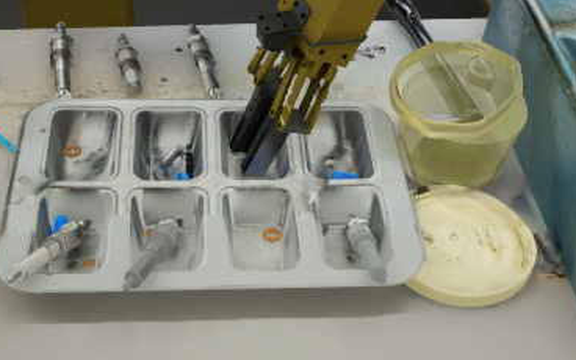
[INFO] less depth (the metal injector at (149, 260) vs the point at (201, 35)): The metal injector at (149, 260).
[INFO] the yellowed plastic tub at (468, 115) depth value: 0.98 m.
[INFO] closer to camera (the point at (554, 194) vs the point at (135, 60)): The point at (554, 194).
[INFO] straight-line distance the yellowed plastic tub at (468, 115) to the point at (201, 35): 0.30 m.
